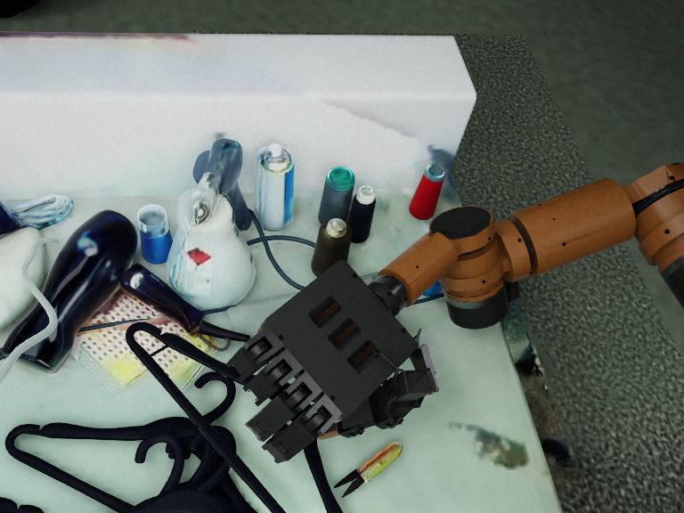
Operator: Is the black hanger seen at (217, 439) nearer the camera than the spray can seen at (271, 194) is? (yes/no)
Robot: yes
Operator: I want to know how far the black hanger seen at (217, 439) is from the spray can seen at (271, 194).
Robot: 36.5 centimetres
Operator: Is point (386, 207) further back in the scene than the hair dryer seen at (91, 255)? (yes/no)
Robot: yes
Operator: Is point (437, 380) farther from the camera than point (403, 277)? (yes/no)
Robot: yes
Operator: I want the depth gap: how far behind point (387, 292) is point (573, 119)?
Robot: 167.4 centimetres
Operator: How far is the hair dryer seen at (91, 255) from point (403, 277)?
Robot: 40.4 centimetres
Operator: depth from camera for point (151, 300)
Robot: 84.6 centimetres
